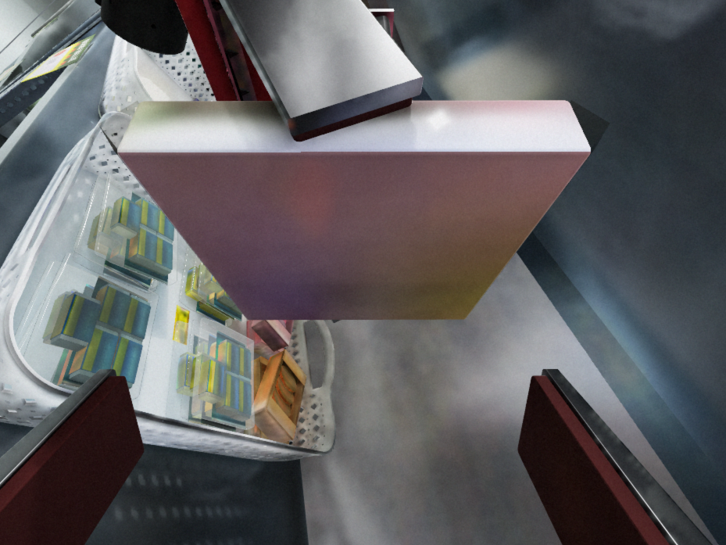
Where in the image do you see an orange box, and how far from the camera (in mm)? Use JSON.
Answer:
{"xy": [273, 396], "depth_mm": 391}

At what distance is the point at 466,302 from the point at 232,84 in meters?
0.114

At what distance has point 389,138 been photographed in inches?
2.41

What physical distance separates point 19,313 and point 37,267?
3.9 cm

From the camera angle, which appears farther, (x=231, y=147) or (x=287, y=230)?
(x=287, y=230)

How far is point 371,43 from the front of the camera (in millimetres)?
62

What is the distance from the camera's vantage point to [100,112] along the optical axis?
1.251 feet

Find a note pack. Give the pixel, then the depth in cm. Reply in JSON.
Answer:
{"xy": [434, 227], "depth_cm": 8.1}

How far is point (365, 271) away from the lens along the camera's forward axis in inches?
3.94

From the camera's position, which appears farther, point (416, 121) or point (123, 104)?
point (123, 104)

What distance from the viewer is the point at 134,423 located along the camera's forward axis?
3.47 inches

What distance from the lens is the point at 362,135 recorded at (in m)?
0.061

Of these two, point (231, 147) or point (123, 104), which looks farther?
point (123, 104)

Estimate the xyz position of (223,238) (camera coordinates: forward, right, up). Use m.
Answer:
(0.084, -0.033, 0.008)

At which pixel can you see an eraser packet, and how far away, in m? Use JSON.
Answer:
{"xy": [230, 406], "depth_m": 0.334}

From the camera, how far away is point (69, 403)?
0.244 feet

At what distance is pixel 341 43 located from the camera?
0.062 meters

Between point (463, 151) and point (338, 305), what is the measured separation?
74mm

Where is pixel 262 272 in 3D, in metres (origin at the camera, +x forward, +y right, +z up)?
(0.100, -0.028, 0.000)

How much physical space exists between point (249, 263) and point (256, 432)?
336mm
